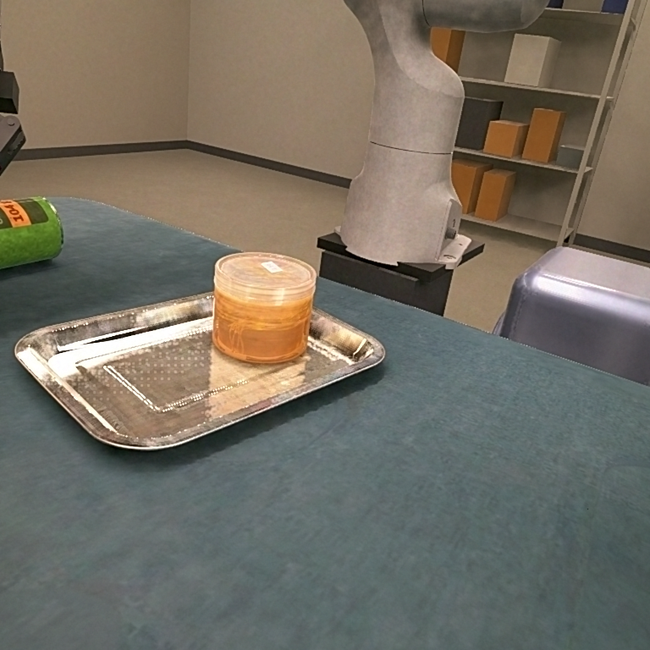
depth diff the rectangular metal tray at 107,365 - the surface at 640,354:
-0.223 meters
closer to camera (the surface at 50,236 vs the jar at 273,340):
the jar at 273,340
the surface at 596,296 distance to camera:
0.693 meters
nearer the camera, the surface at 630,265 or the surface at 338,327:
the surface at 338,327
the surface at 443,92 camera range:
0.690 meters
